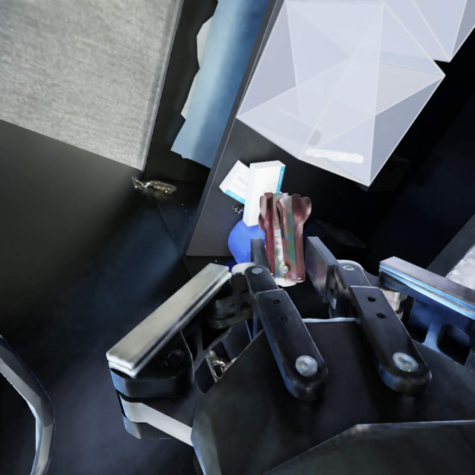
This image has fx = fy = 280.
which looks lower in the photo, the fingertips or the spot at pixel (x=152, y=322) the spot at pixel (x=152, y=322)
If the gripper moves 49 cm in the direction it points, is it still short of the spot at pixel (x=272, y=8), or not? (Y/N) N
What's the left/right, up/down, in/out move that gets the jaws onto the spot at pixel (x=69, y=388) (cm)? 17.5 cm to the left, 14.4 cm down, 2.5 cm forward
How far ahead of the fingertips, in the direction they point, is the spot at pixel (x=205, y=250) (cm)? 34.4 cm
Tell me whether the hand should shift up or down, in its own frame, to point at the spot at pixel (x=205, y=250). down
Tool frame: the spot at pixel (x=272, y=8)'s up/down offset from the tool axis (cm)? 20.1 cm up
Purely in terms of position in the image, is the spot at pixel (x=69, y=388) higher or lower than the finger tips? lower
